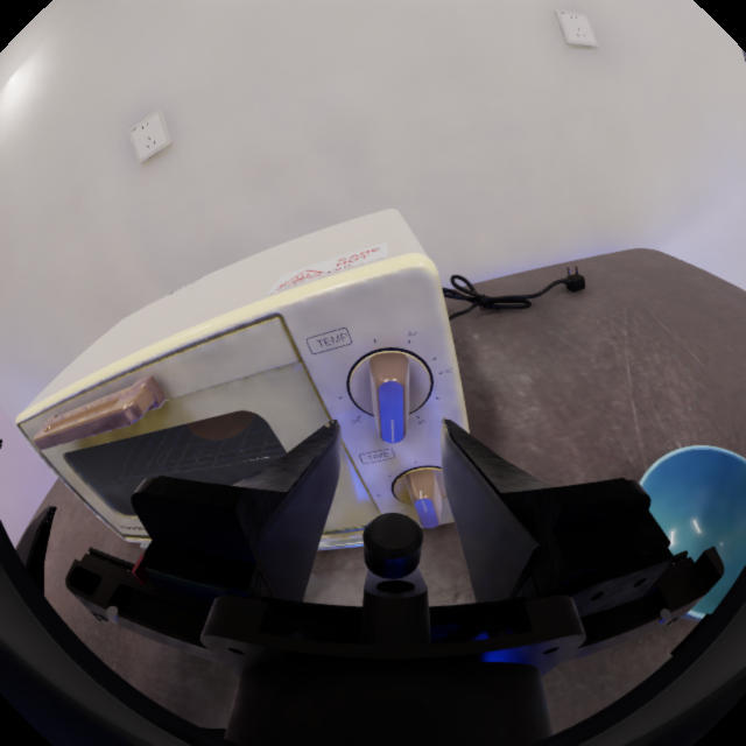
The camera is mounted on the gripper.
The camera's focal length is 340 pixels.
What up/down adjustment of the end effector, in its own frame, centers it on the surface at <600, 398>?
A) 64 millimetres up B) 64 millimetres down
B
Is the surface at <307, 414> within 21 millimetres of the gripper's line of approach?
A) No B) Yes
A
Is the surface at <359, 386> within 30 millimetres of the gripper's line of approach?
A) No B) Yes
B
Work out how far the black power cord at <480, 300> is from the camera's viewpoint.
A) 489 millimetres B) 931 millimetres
A
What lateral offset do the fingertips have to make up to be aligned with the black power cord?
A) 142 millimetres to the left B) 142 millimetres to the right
B
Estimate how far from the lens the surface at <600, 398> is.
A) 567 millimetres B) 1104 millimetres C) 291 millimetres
C
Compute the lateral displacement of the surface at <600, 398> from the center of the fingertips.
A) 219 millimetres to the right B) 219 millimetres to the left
A
